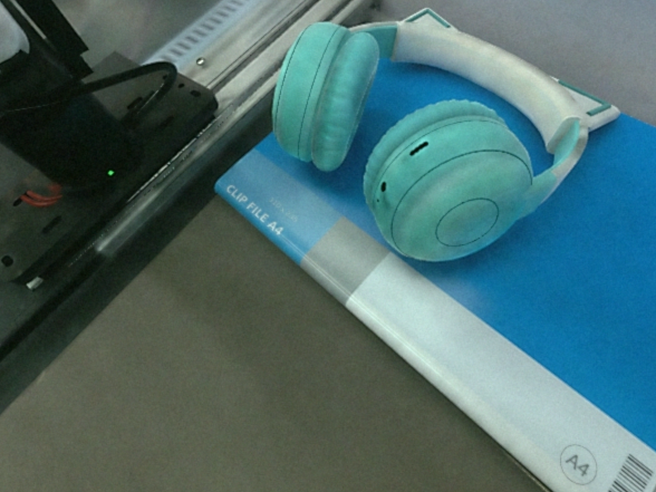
What depth does the camera see the spot at (354, 8) at?

351 mm

So how far away from us is the turquoise headphones located at (472, 174) in this picture?

151 mm

Can you tell me which is farther away, the spot at (301, 88) or the spot at (337, 321)?

the spot at (337, 321)

How far off is the spot at (92, 238) from whoever took this picture?

278 mm

The spot at (420, 413) — depth?

196 mm

Estimate the camera's range to the spot at (503, 455).

182 mm

How far away from the viewer does the spot at (243, 432) sit?

205 mm

